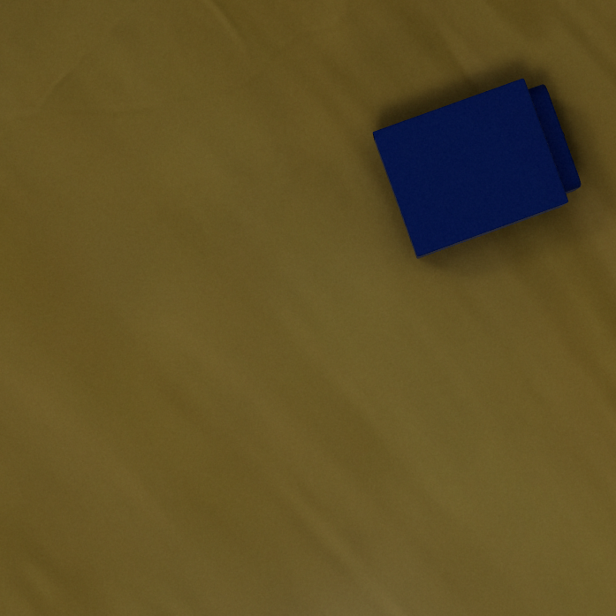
| the blue brick real width (centimetres) | 4 |
| viewer distance to the blue brick (centimetres) | 63 |
